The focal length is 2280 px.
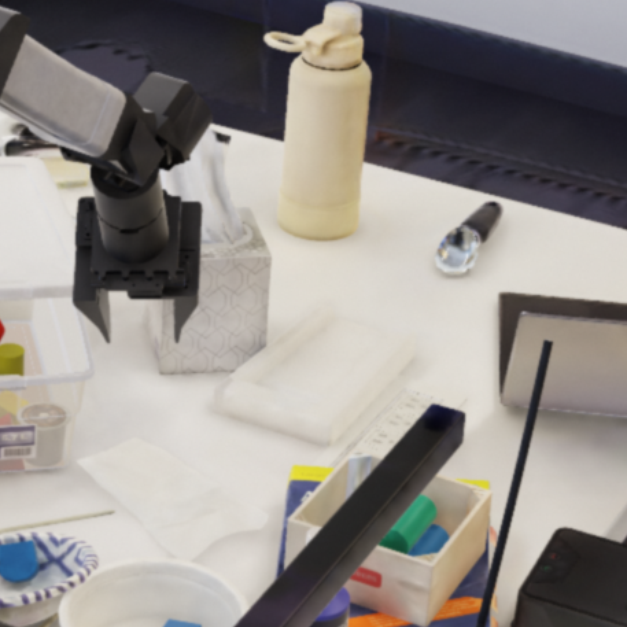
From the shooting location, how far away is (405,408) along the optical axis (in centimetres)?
226.5

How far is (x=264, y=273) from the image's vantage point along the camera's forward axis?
226.2 cm

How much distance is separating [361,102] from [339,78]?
1.64 inches

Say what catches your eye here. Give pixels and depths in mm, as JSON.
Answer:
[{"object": "black box", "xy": [586, 581], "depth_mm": 1906}, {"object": "cream water bottle", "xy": [323, 109], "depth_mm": 2503}, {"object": "white paper towel", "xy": [128, 476], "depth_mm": 2108}]

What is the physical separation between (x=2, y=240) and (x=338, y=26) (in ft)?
1.561

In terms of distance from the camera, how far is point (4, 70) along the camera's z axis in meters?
1.607

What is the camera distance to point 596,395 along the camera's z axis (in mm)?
2227

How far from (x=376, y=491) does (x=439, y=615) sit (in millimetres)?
785

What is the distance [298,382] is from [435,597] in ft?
1.437

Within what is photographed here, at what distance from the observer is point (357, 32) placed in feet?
8.217

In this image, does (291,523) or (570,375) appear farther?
(570,375)

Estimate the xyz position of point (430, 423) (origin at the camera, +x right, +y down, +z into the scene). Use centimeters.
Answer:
(6.0, 5.7, 118.8)

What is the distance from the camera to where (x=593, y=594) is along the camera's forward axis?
1890 mm

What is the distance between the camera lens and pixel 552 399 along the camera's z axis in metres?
2.248

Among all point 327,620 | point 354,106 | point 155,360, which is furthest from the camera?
point 354,106

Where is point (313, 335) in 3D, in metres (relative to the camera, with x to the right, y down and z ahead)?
(0.000, 0.023, 2.349)

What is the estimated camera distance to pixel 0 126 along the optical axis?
2694mm

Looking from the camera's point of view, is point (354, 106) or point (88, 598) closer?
point (88, 598)
